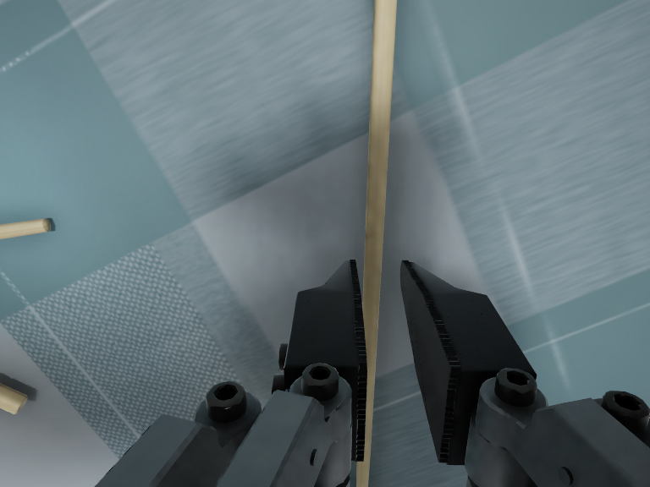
Input: farther from camera: the wooden chopstick at (378, 82) or pixel (317, 346)?
Output: The wooden chopstick at (378, 82), by depth.
Input: In this picture, how far from the camera is pixel (361, 345)?
Output: Roughly 7.8 cm.
Input: How far does the camera sit from pixel (505, 453)?
Output: Estimated at 6.4 cm.
Input: Work out how far pixel (333, 279) is from the camera's viewpoint.
Output: Somewhere near 10.7 cm.
